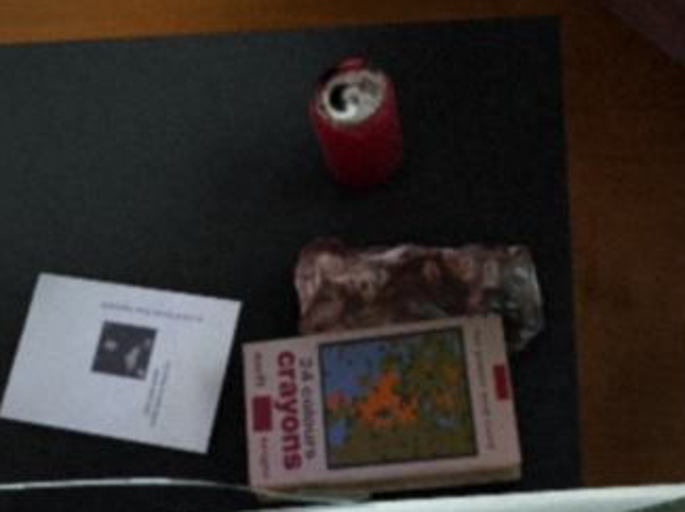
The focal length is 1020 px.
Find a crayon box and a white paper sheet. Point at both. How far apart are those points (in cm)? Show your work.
Crayon box: pixel (412, 411), depth ≈ 77.0 cm
White paper sheet: pixel (154, 365), depth ≈ 86.1 cm
Gap across the image ≈ 20.7 cm
Depth gap = 86.1 - 77.0 = 9.1 cm
Total distance = sqrt(gap across the image^2 + depth gap^2) = sqrt(20.7^2 + 9.1^2) = 22.6 cm
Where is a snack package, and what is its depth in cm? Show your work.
Position in the image: (500, 272)
Opposite edges: (297, 287), (541, 301)
Apparent size = sqrt((541 - 297)^2 + (301 - 287)^2) = 244 px
Actual size ≈ 19.1 cm
Distance = focal length * actual size / apparent size = 1020 * 19.1 / 244 = 79.8 cm
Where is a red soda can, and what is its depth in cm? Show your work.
Position in the image: (350, 114)
Opposite edges: (316, 129), (398, 117)
Apparent size = sqrt((398 - 316)^2 + (129 - 117)^2) = 83 px
Actual size ≈ 6.6 cm
Distance = focal length * actual size / apparent size = 1020 * 6.6 / 83 = 81.1 cm
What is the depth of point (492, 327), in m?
0.780
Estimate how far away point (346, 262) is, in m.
0.808
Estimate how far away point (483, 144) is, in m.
0.876
